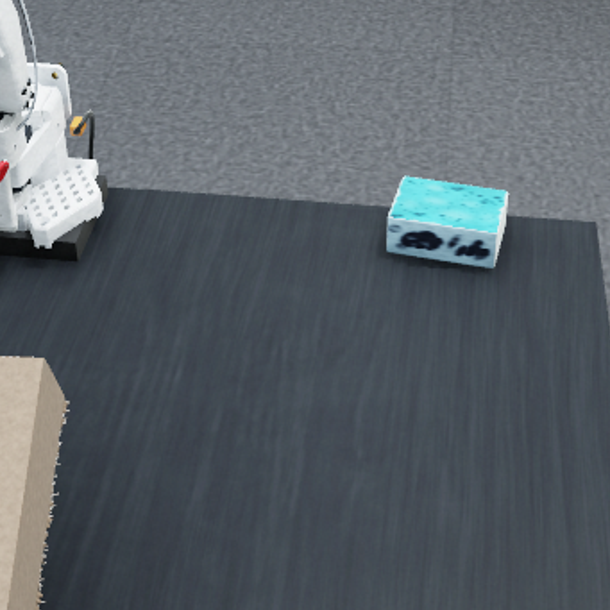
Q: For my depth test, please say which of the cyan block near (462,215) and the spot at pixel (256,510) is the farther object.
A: the cyan block near (462,215)
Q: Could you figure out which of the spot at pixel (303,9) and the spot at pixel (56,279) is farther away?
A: the spot at pixel (303,9)
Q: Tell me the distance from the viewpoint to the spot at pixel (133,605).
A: 672 millimeters
